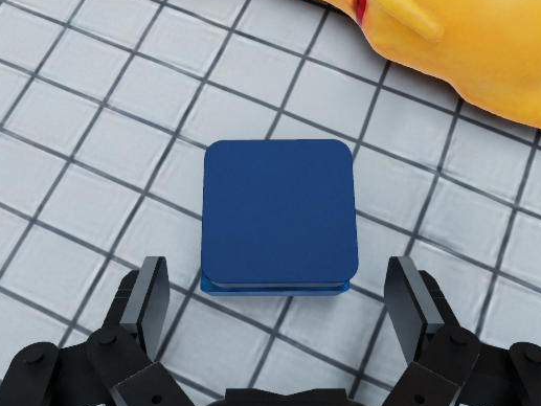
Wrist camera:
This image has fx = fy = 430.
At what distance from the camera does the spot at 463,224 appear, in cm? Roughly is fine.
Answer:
Around 23 centimetres.
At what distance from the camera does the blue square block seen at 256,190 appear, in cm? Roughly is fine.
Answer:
Around 18 centimetres.
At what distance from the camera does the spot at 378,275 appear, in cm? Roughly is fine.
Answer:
Around 22 centimetres.
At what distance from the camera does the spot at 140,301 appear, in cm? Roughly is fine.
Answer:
Around 14 centimetres.
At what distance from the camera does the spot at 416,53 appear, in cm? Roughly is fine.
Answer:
Around 22 centimetres.
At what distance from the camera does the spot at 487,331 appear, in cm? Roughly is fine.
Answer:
Around 22 centimetres.
